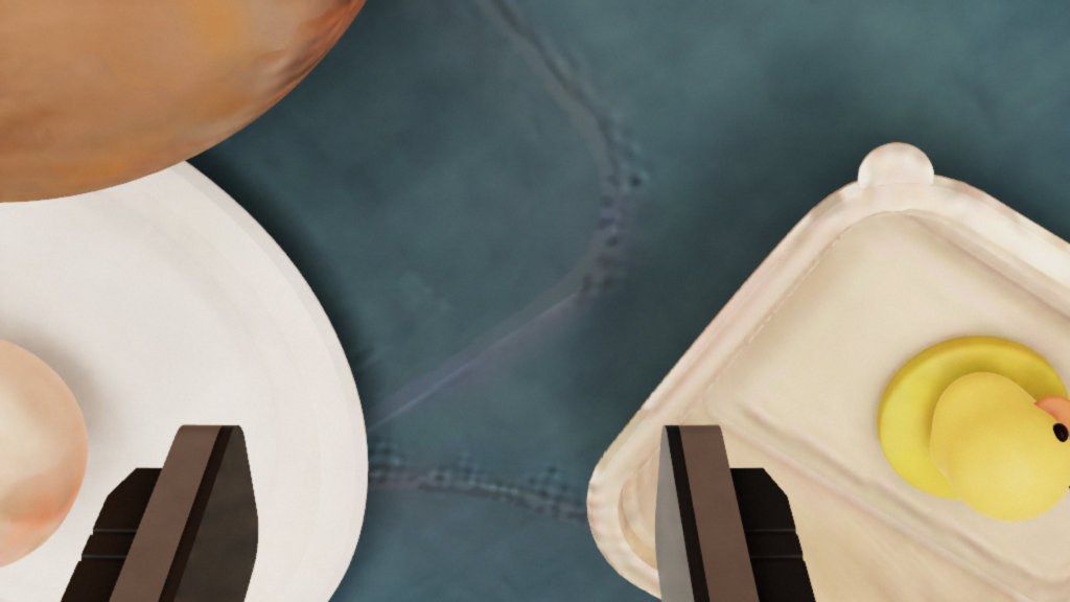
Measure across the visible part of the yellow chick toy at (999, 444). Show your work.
Physical size ≈ 3.6 cm
Opposite edges: (999, 375), (999, 520)
Apparent size = 520 − 375 = 145 px
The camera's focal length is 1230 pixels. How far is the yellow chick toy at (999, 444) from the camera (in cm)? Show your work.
Distance = focal length × physical size / apparent size = 1230 × 3.6 / 145 = 30.5 cm
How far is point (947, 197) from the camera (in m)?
0.248
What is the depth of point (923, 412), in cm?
32.2
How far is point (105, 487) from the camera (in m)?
0.366
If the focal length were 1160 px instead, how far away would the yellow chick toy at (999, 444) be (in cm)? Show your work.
Distance = focal length × physical size / apparent size = 1160 × 3.6 / 145 = 28.8 cm
